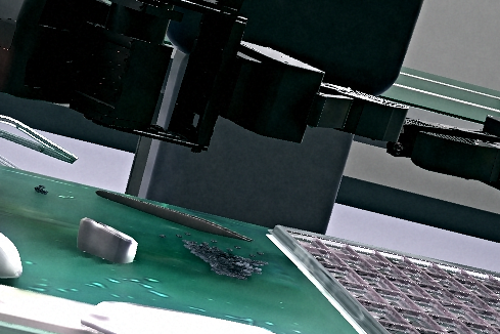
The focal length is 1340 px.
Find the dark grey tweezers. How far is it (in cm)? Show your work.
Location: (190, 222)
Endpoints: (98, 190), (251, 241)
Size in pixels = sqrt((251 - 98)**2 + (241 - 190)**2) = 161 px
Actual size ~ 13.5 cm
Distance from the camera = focal length * actual size / size in pixels = 1340 * 13.5 / 161 = 112.4 cm
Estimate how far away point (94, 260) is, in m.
0.91
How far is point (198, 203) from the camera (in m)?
1.27
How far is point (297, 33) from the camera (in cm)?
122.9
